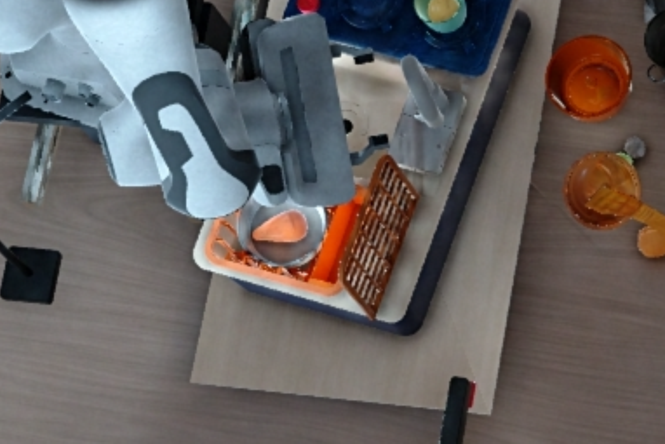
How wide is the orange bowl near [559, 68] from the gripper's point of view in metres? Leave out the unit.
0.09
i need the depth for the orange bowl near [559, 68]
Use metres. Leave out the unit.
4.32
